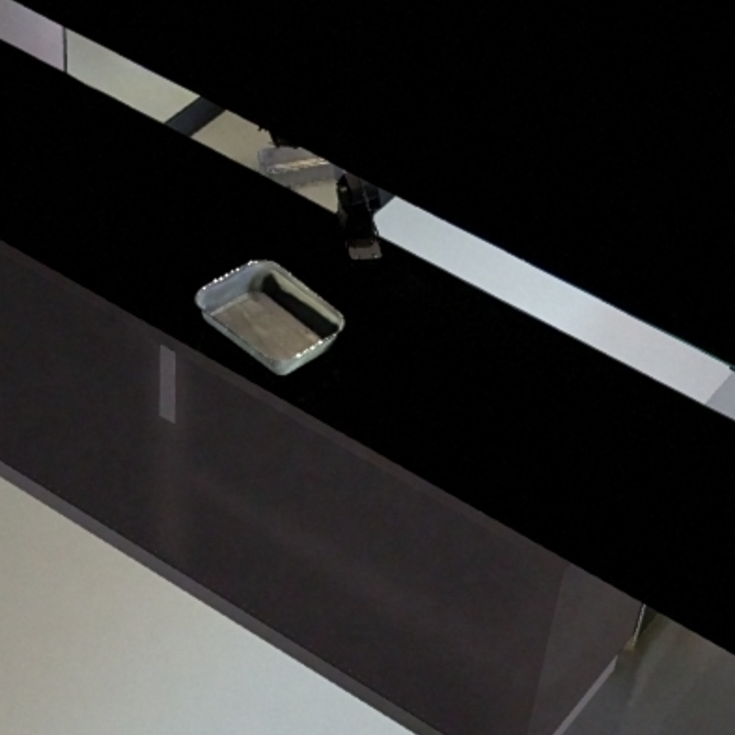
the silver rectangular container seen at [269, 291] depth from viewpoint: 4.63 m
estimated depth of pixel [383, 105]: 3.76 m
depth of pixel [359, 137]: 3.84 m
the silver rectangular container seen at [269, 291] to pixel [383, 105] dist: 0.95 m
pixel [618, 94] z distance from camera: 3.43 m
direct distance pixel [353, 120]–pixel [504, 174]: 0.32 m
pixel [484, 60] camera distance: 3.56 m
